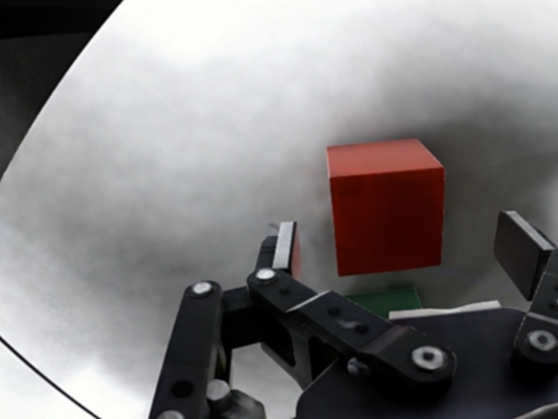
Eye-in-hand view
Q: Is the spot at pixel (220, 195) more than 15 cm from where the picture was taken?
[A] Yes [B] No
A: A
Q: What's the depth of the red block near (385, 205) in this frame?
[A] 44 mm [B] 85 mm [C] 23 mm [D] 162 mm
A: D
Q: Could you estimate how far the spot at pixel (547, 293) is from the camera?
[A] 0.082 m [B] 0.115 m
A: A
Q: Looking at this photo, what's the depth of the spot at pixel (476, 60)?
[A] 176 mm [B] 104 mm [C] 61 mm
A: A
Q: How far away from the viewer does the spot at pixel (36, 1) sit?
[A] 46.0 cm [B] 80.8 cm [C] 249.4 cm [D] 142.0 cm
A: A
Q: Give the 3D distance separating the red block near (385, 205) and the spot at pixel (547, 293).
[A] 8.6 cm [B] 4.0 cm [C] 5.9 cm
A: A
